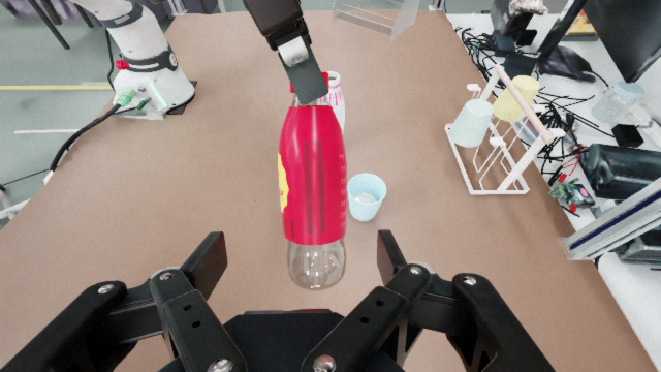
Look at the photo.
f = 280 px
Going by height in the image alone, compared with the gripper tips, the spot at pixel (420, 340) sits lower.
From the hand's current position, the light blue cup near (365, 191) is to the right.
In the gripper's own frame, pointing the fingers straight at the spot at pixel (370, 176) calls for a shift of 10.9 centimeters right and 7.4 centimeters down.
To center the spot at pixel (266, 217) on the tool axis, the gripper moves 11.1 centimeters left and 16.8 centimeters down.
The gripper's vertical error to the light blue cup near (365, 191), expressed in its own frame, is 11.6 centimeters down.
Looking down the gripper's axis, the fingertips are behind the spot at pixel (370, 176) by 39.3 centimeters.
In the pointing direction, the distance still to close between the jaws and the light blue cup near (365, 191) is 41.7 centimeters.
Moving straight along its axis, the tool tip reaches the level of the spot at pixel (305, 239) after 4.6 centimeters.
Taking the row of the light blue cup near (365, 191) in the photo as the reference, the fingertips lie below it.
